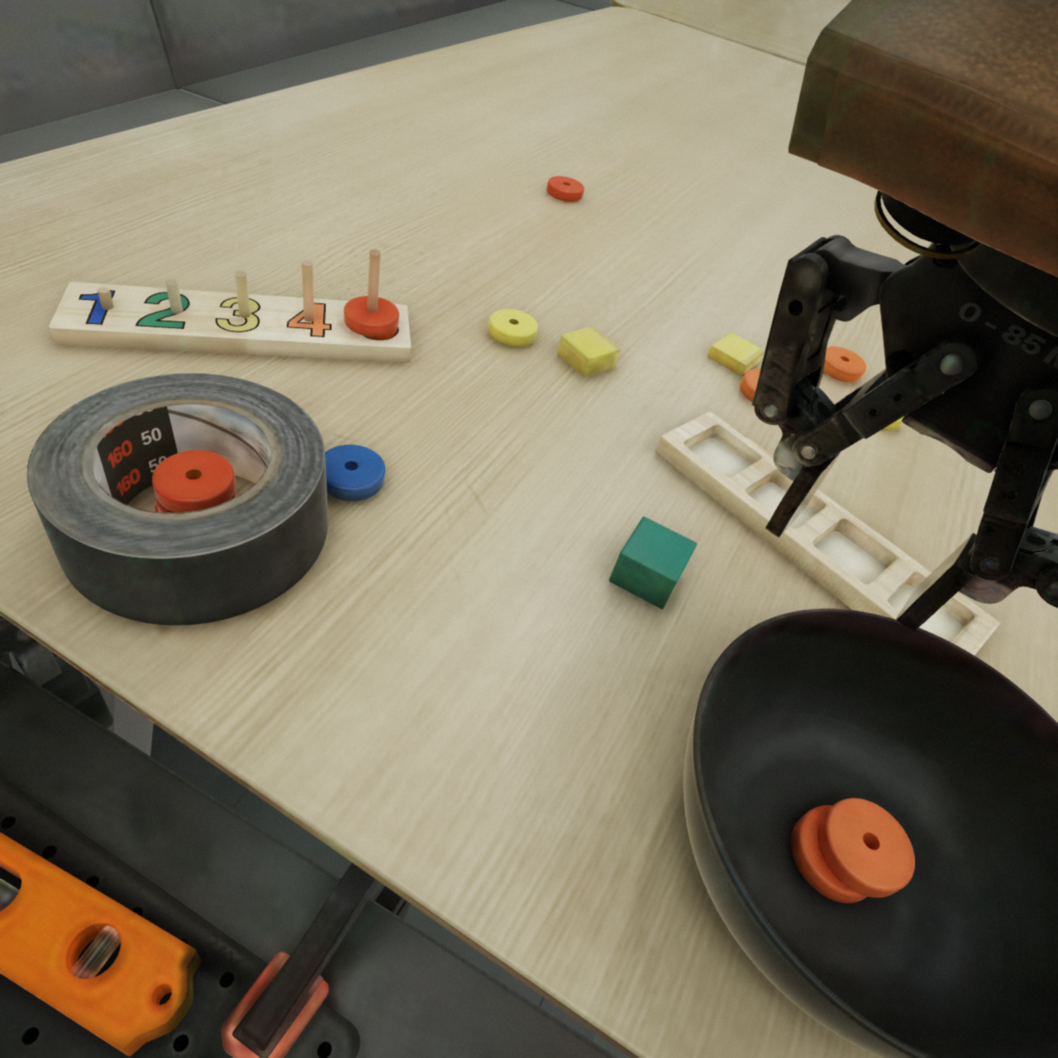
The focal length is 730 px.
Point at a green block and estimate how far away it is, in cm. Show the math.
Position in the image: (648, 553)
Edges: (634, 595), (669, 529)
Apparent size = √((669 − 634)² + (595 − 529)²) = 75 px
Real size ≈ 4.1 cm
Distance = focal length × real size ÷ apparent size = 730 × 4.1 ÷ 75 = 39.9 cm
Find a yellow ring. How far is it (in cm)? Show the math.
Position in the image: (525, 326)
Edges: (488, 323), (537, 332)
Apparent size = √((537 − 488)² + (332 − 323)²) = 50 px
Real size ≈ 3.6 cm
Distance = focal length × real size ÷ apparent size = 730 × 3.6 ÷ 50 = 52.6 cm
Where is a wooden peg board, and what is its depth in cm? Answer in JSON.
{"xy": [302, 332], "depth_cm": 48.3}
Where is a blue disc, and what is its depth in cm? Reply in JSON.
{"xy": [350, 482], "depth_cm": 40.1}
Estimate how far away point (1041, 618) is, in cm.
44.1
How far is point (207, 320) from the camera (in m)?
0.47
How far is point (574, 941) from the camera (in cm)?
27.6
